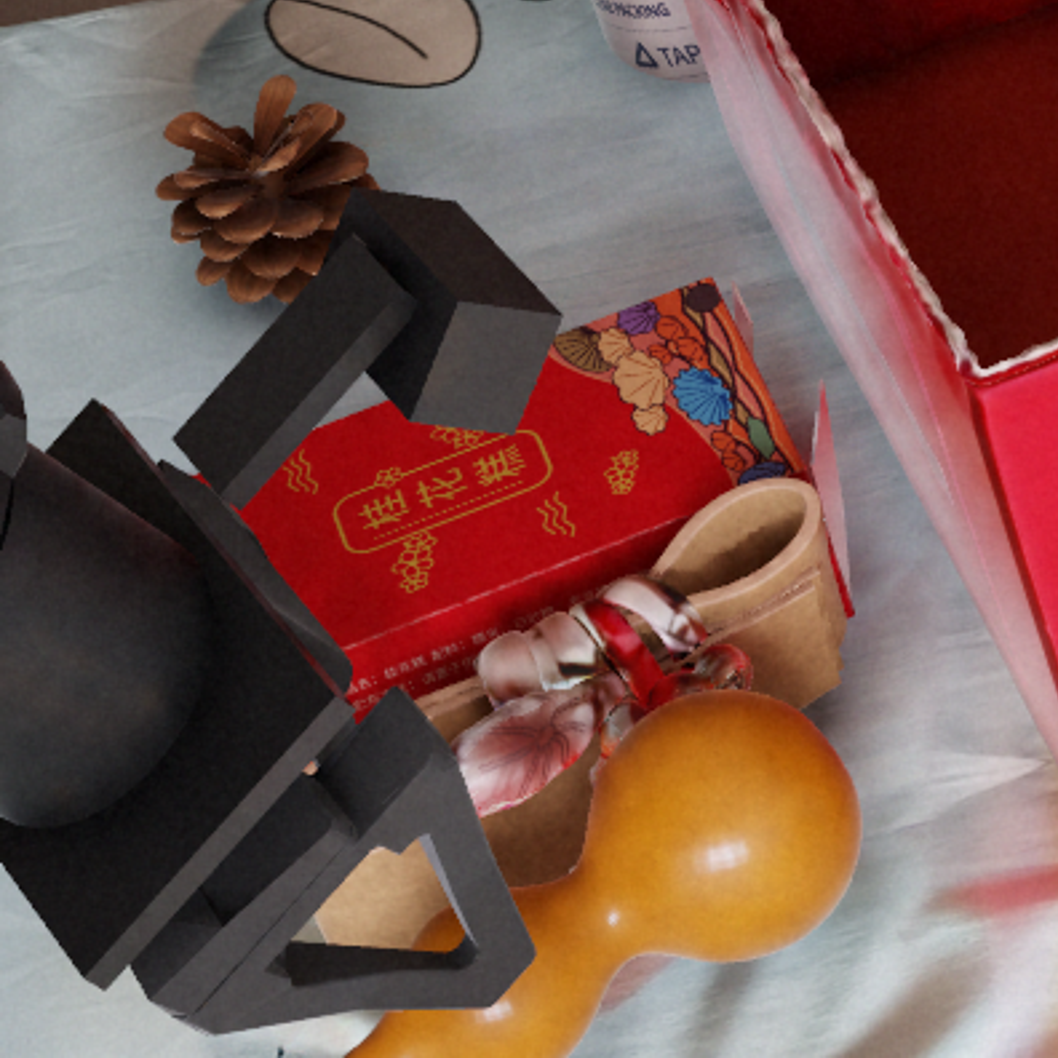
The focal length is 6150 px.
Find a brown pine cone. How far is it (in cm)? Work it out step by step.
Pixel: (284, 209)
Edges: (203, 250), (316, 101)
Size in pixels = sqrt((316 - 203)**2 + (250 - 101)**2) = 187 px
Actual size ~ 4.4 cm
Distance = focal length * actual size / size in pixels = 6150 * 4.4 / 187 = 144.7 cm
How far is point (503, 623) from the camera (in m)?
1.235
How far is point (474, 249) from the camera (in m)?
1.077
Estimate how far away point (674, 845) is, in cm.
115.5
